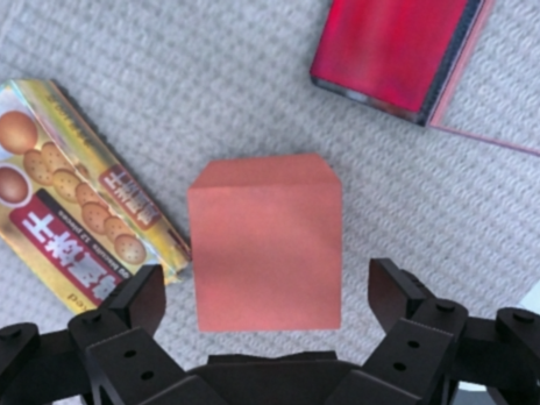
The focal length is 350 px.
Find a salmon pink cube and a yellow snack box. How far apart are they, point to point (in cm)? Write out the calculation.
Salmon pink cube: at (263, 243), depth: about 16.4 cm
Yellow snack box: at (70, 233), depth: about 21.3 cm
Difference across the image: about 11.9 cm
Depth difference = 21.3 - 16.4 = 4.9 cm
Total distance = sqrt(difference across the image^2 + depth difference^2) = sqrt(11.9^2 + 4.9^2) = 12.9 cm
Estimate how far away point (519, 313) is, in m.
0.094
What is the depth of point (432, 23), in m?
0.194
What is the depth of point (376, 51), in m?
0.197
